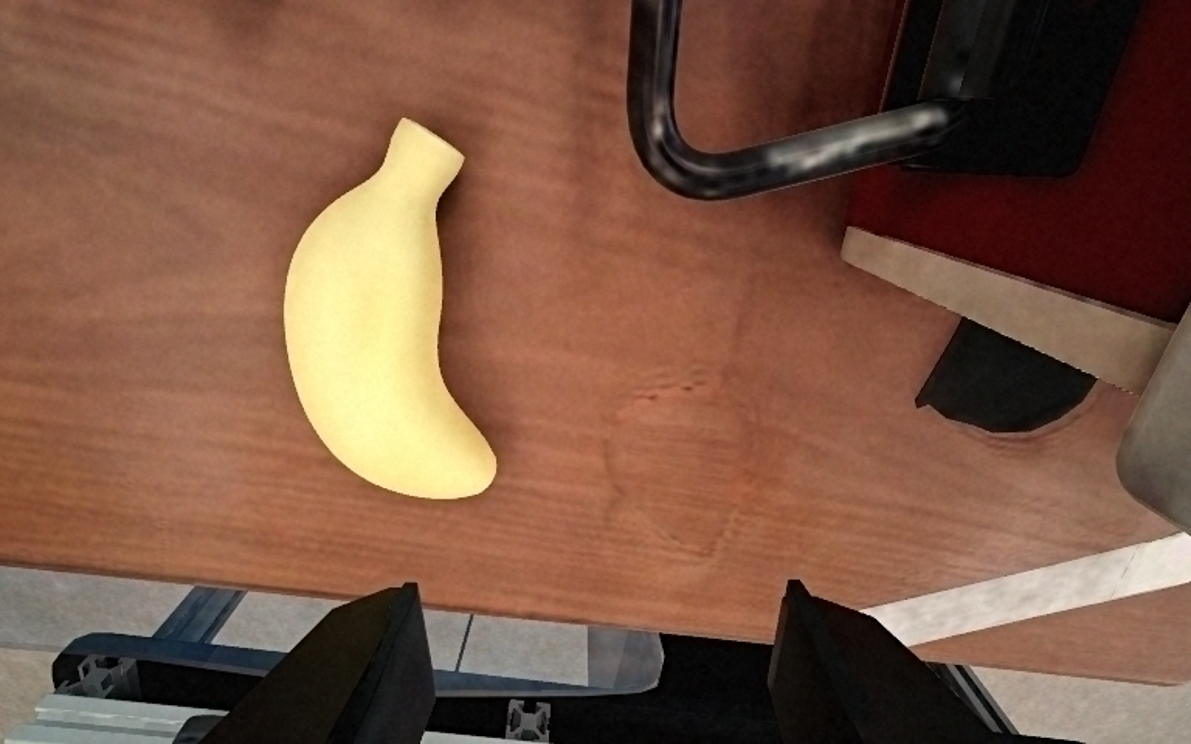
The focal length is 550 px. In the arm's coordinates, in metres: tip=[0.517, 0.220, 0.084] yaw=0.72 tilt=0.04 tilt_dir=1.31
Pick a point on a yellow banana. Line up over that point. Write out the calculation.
Yellow banana: pixel (371, 392)
Going straight down, the gripper lands at: (591, 400)
Offset right in the image ≈ -0.050 m
Offset up in the image ≈ 0.017 m
Image right, in the arm's axes = (cos(yaw), sin(yaw)) = (cos(0.72), sin(0.72)) = (0.752, 0.659)
Image up, in the arm's axes = (-sin(yaw), cos(yaw)) = (-0.659, 0.752)
Move = offset right × image right + offset up × image up = -0.050 × (0.752, 0.659) + 0.017 × (-0.659, 0.752) = (-0.049, -0.020) m
Goal = tip + move = (0.517, 0.220) + (-0.049, -0.020) = (0.468, 0.200) m
Length of the move = √((-0.049)² + (-0.020)²) = 0.053 m
Already lined up (within 0.02 m)? 0.053 ≥ 0.02, so no
